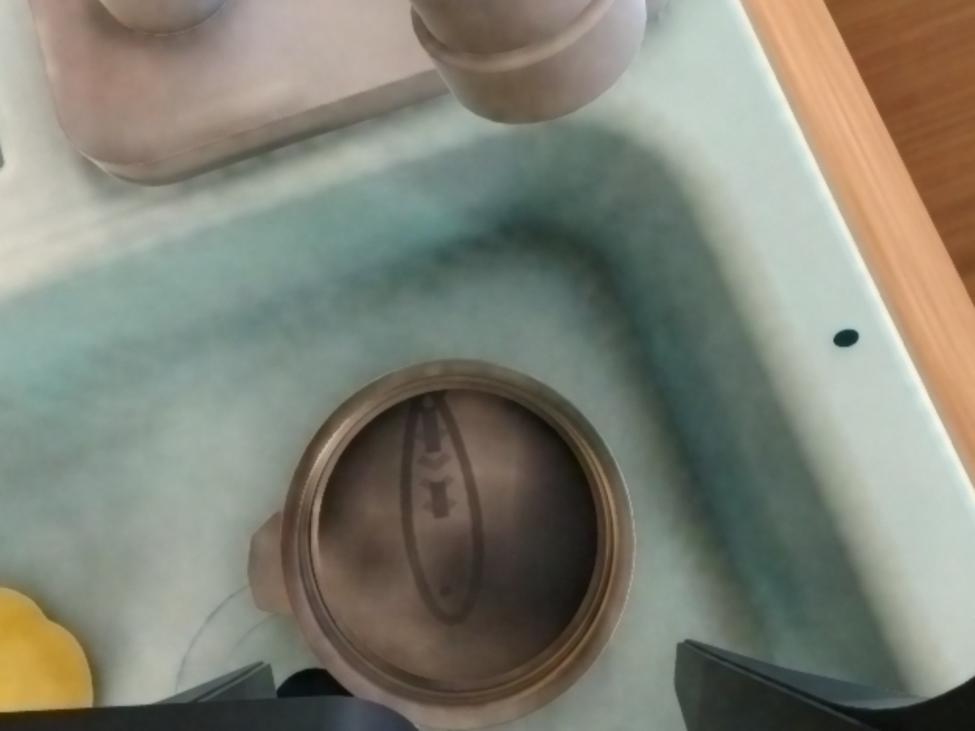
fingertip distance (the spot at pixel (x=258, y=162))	4 inches
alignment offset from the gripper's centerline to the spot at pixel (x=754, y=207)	Right 2 inches; up 3 inches
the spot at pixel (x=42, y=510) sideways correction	Left 4 inches
